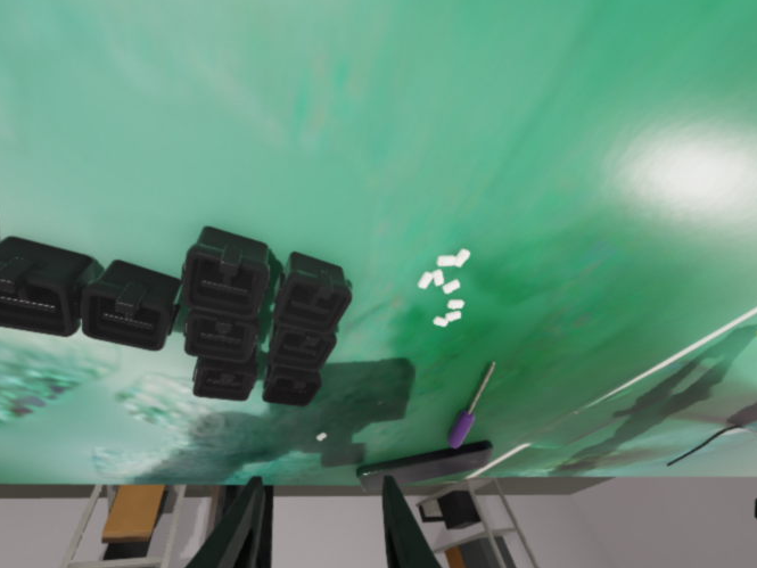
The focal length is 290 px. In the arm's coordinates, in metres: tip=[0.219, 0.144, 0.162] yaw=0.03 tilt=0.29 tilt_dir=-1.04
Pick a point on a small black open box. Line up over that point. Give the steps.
Small black open box: pixel (306, 346)
Going straight down, the gripper lands at: (310, 339)
Gap right in the picture ≈ -0.002 m
Gap up in the picture ≈ 0.006 m, after correcting for the viewing angle (in raw pixels, the point is below the landing spot)
Picture right, in the arm's axes = (cos(yaw), sin(yaw)) = (cos(0.03), sin(0.03)) = (1.000, 0.030)
Picture up, in the arm's axes = (-sin(yaw), cos(yaw)) = (-0.030, 1.000)
Move = gap right · picture right + gap up · picture up = -0.002 · (1.000, 0.030) + 0.006 · (-0.030, 1.000) = (-0.002, 0.006) m
Target = tip + move = (0.219, 0.144) + (-0.002, 0.006) = (0.217, 0.150) m
Distance to move = √((-0.002)² + 0.006²) = 0.006 m
Lined up to begin with (within 0.02 m)? 0.006 < 0.02, so yes
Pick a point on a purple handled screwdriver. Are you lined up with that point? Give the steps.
Purple handled screwdriver: pixel (462, 428)
Going straight down, the gripper lands at: (310, 339)
Gap right in the picture ≈ 0.133 m
Gap up in the picture ≈ -0.140 m
Picture right, in the arm's axes = (cos(yaw), sin(yaw)) = (cos(0.03), sin(0.03)) = (1.000, 0.030)
Picture up, in the arm's axes = (-sin(yaw), cos(yaw)) = (-0.030, 1.000)
Move = gap right · picture right + gap up · picture up = 0.133 · (1.000, 0.030) + (-0.140) · (-0.030, 1.000) = (0.137, -0.136) m
Target = tip + move = (0.219, 0.144) + (0.137, -0.136) = (0.356, 0.008) m
Distance to move = √(0.137² + (-0.136)²) = 0.193 m
Lined up (within 0.02 m)? 0.193 ≥ 0.02, so no
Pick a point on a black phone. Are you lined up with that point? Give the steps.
Black phone: pixel (438, 466)
Going straight down, the gripper lands at: (310, 339)
Gap right in the picture ≈ 0.134 m
Gap up in the picture ≈ -0.239 m
Picture right, in the arm's axes = (cos(yaw), sin(yaw)) = (cos(0.03), sin(0.03)) = (1.000, 0.030)
Picture up, in the arm's axes = (-sin(yaw), cos(yaw)) = (-0.030, 1.000)
Move = gap right · picture right + gap up · picture up = 0.134 · (1.000, 0.030) + (-0.239) · (-0.030, 1.000) = (0.141, -0.235) m
Target = tip + move = (0.219, 0.144) + (0.141, -0.235) = (0.360, -0.091) m
Distance to move = √(0.141² + (-0.235)²) = 0.274 m
Lined up (within 0.02 m)? 0.274 ≥ 0.02, so no
